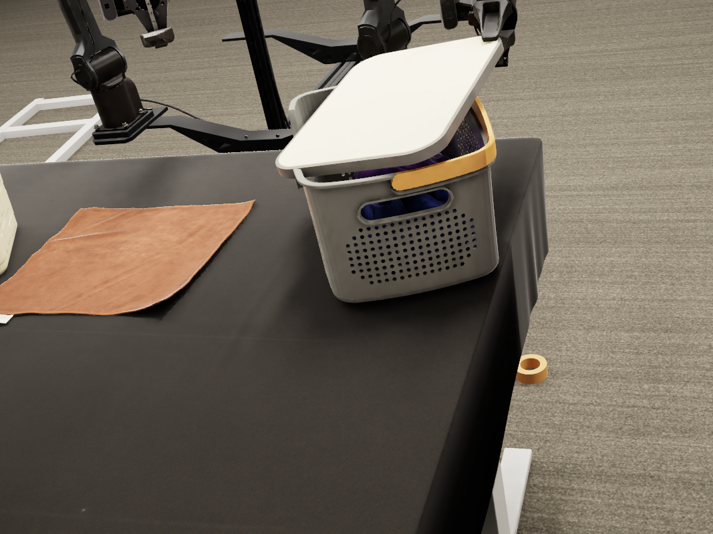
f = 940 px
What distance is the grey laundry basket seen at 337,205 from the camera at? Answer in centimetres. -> 119
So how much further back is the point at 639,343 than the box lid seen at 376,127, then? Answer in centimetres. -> 107
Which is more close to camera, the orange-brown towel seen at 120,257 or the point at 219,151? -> orange-brown towel seen at 120,257
